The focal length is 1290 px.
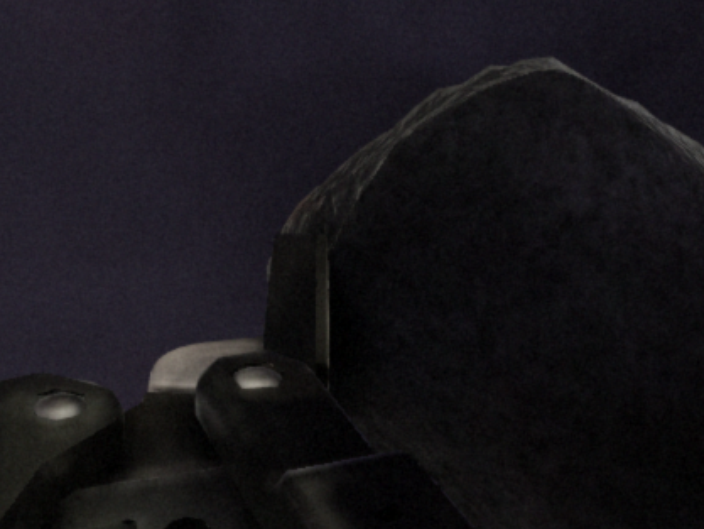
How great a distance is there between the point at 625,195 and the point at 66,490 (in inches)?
2.75

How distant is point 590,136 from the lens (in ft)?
0.48

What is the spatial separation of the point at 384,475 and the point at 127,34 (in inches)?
4.31

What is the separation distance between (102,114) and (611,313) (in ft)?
0.31

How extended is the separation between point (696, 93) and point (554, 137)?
7.4 cm

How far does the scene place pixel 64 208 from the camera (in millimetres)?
212

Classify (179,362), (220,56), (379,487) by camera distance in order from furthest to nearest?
(220,56), (179,362), (379,487)

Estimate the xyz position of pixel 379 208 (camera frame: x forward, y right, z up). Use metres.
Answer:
(0.153, 0.003, 0.007)

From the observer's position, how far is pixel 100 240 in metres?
0.22

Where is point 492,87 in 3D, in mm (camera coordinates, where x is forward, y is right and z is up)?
(149, 16, 20)

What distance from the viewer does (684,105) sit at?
213mm

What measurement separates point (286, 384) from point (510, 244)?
0.112ft

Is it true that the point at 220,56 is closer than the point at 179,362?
No

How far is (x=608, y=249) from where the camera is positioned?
0.14 meters

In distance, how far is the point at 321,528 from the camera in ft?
0.32

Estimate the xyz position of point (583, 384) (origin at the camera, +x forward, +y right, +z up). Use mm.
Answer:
(141, 25, -13)

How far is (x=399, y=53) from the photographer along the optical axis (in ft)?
0.65

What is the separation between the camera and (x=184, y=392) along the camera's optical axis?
0.436 ft

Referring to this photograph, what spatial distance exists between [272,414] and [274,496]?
1.4 cm

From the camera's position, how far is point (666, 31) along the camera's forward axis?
19.8 centimetres

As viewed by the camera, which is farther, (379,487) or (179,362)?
(179,362)

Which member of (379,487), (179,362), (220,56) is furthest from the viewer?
(220,56)
